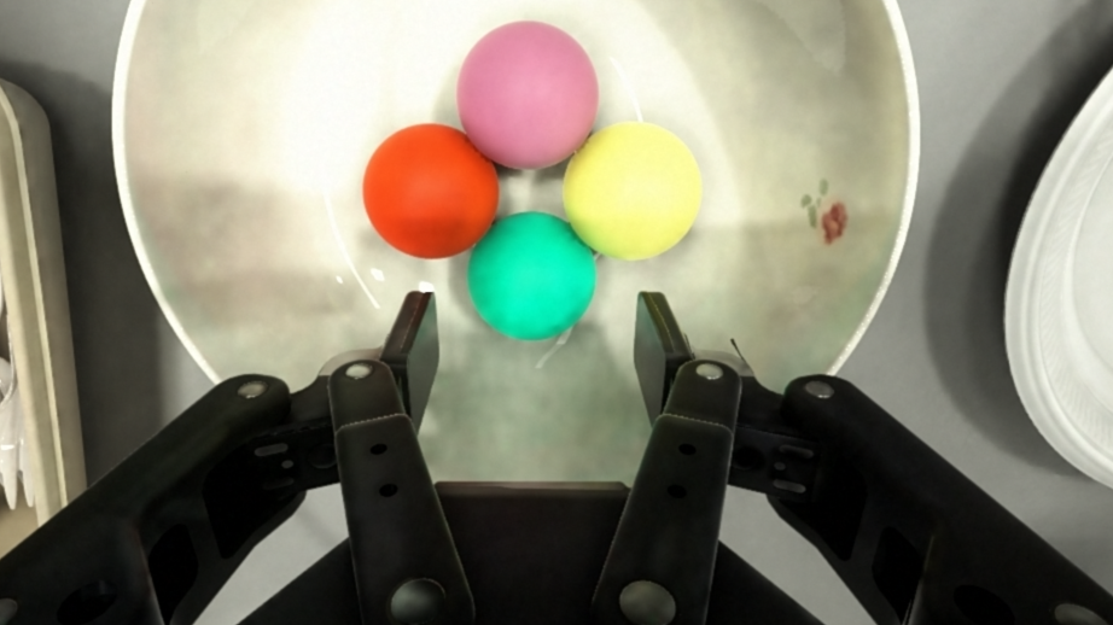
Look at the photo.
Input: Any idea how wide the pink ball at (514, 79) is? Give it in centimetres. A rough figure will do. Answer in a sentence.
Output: The pink ball at (514, 79) is roughly 4 centimetres across.
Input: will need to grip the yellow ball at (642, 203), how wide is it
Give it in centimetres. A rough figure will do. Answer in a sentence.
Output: The physical width of the yellow ball at (642, 203) comes out to 4 centimetres.
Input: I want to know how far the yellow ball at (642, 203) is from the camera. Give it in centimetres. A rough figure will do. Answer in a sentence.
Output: The z-distance from the camera to the yellow ball at (642, 203) is 16 centimetres.
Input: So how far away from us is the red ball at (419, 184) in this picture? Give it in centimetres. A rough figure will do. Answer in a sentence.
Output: In camera coordinates, the red ball at (419, 184) has a depth of 16 centimetres.
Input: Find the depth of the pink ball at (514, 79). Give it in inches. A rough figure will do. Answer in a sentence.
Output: In camera coordinates, the pink ball at (514, 79) has a depth of 6 inches.
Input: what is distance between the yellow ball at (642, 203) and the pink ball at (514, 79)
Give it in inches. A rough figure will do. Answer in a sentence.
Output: The estimated distance from the pink ball at (514, 79) to the yellow ball at (642, 203) is 2 inches.
